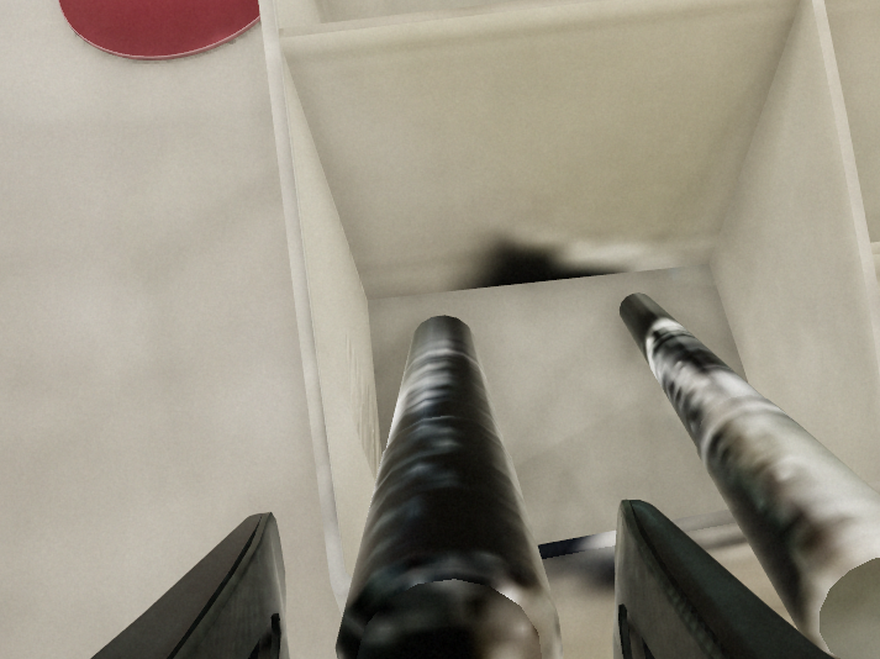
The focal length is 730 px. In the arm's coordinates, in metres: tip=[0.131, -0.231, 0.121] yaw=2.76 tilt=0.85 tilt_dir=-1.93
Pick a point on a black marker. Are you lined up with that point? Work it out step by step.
Black marker: pixel (451, 475)
Where the gripper would land if lowered vertically: (452, 565)
Offset right in the picture ≈ 0.001 m
Offset up in the picture ≈ 0.010 m
Picture right, in the arm's axes = (cos(yaw), sin(yaw)) = (cos(2.76), sin(2.76)) = (-0.928, 0.372)
Picture up, in the arm's axes = (-sin(yaw), cos(yaw)) = (-0.372, -0.928)
Move = offset right · picture right + offset up · picture up = 0.001 · (-0.928, 0.372) + 0.010 · (-0.372, -0.928) = (-0.005, -0.009) m
Target = tip + move = (0.131, -0.231) + (-0.005, -0.009) = (0.126, -0.240) m
Length of the move = √((-0.005)² + (-0.009)²) = 0.010 m
Lined up (within 0.02 m)? 0.010 < 0.02, so yes
